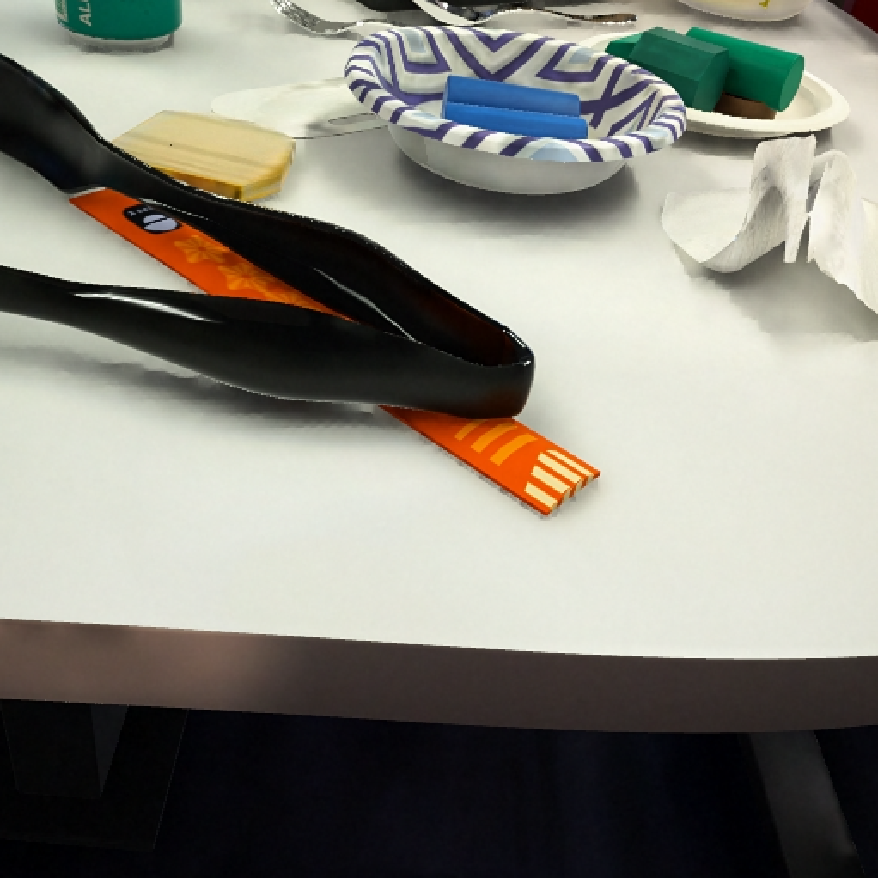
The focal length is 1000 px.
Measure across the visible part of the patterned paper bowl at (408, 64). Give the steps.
Actual size: about 13.7 cm
Edges: (350, 90), (681, 134)
Size in the image = sqrt((681 - 350)^2 + (134 - 90)^2) = 334 px
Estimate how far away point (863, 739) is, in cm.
113.8
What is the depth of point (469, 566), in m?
0.246
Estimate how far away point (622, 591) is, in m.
0.244
